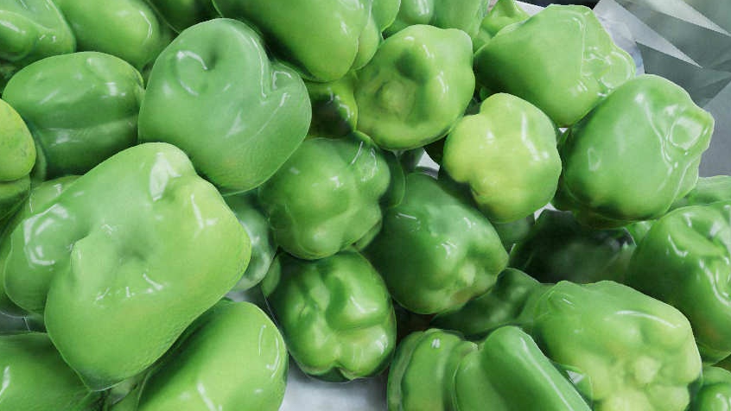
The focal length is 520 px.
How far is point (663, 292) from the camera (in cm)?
29.1
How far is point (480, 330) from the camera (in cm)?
33.4
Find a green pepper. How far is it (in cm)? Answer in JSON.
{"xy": [151, 204], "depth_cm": 22.9}
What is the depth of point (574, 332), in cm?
27.4
